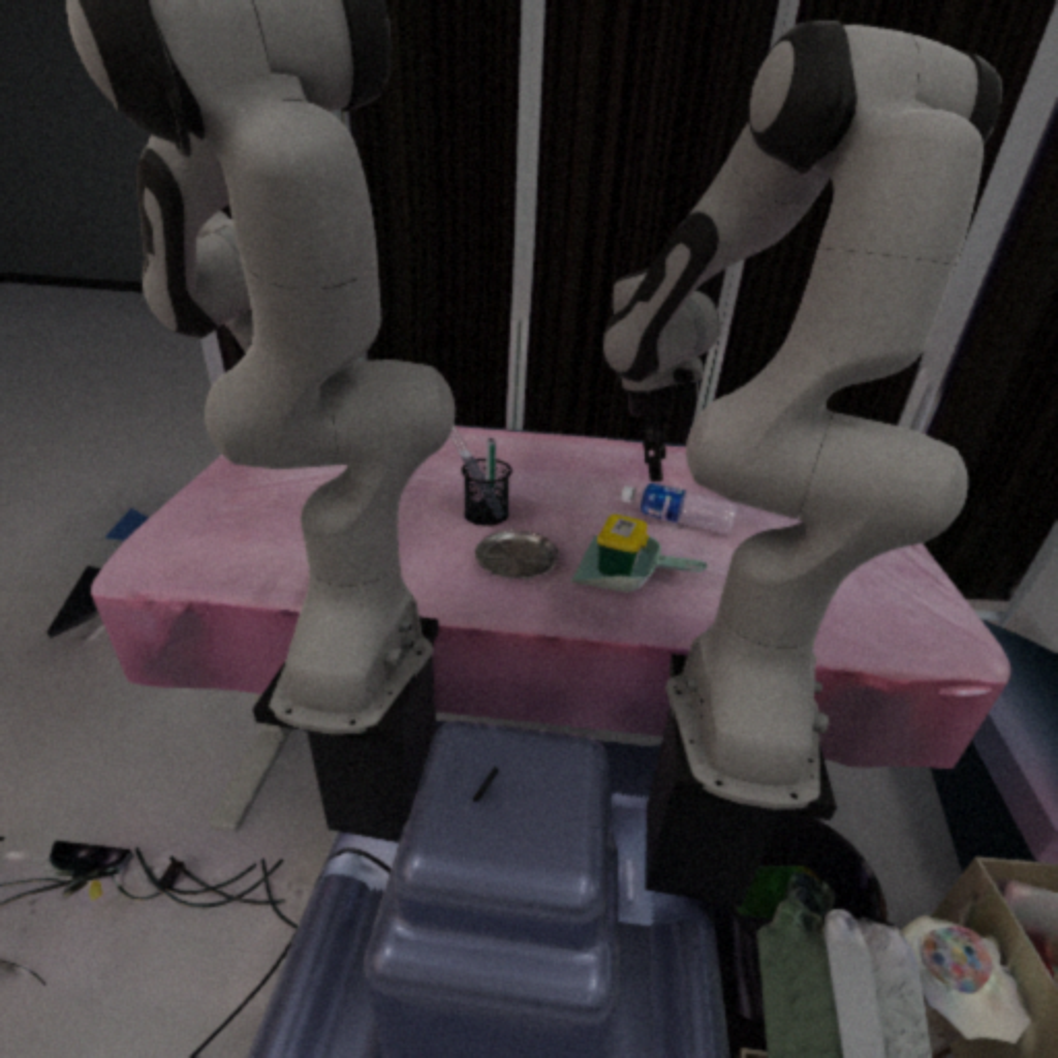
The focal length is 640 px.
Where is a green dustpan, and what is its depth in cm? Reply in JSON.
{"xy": [645, 556], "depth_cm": 110.1}
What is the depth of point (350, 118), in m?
1.60
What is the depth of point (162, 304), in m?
0.76
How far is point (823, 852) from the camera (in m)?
1.19
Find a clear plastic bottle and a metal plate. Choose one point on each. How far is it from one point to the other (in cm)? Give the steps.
Clear plastic bottle: pixel (664, 509), depth ≈ 117.1 cm
Metal plate: pixel (492, 554), depth ≈ 108.8 cm
Difference in the image plane ≈ 31.9 cm
Depth difference = 117.1 − 108.8 = 8.3 cm
Distance = √(difference in the image plane² + depth difference²) = √(31.9² + 8.3²) = 33.0 cm
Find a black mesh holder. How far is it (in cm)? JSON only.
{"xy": [488, 519], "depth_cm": 115.8}
